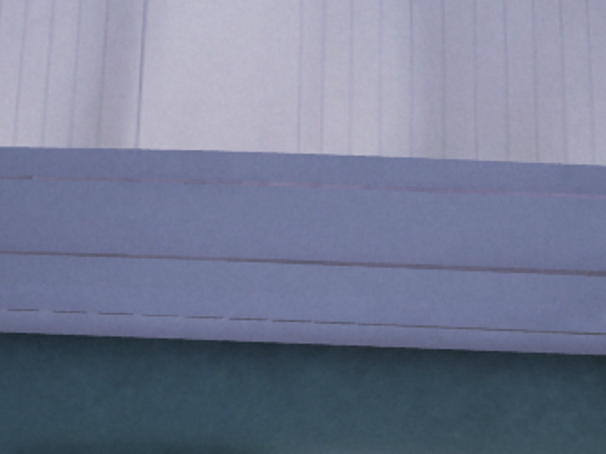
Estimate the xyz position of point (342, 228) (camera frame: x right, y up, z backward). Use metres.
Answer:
(0.011, -0.001, -0.918)

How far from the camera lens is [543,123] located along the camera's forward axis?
2.956ft

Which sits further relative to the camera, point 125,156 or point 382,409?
point 382,409

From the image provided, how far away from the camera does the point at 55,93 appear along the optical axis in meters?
0.901

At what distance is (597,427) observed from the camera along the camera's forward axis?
0.953m

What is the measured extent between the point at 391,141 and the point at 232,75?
5.0cm

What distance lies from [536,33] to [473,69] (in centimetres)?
2.3

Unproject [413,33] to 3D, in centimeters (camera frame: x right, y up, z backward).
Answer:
(3.2, 5.5, -91.8)

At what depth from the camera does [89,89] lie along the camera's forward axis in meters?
0.902

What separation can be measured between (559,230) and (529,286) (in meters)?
0.027

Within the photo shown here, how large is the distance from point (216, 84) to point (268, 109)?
0.017 metres

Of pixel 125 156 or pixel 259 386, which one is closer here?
pixel 125 156

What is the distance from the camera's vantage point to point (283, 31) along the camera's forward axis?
916 millimetres

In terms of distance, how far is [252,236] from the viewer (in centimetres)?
92.1

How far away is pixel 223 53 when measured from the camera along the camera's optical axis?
35.86 inches

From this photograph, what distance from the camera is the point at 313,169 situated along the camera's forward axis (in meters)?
0.897

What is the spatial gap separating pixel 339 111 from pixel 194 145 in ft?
0.139

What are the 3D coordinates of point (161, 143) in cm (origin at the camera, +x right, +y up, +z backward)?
(-3.9, 2.3, -89.1)

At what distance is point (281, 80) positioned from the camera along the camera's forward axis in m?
0.906

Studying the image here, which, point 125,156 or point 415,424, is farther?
point 415,424

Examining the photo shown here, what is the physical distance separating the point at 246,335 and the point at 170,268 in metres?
0.041
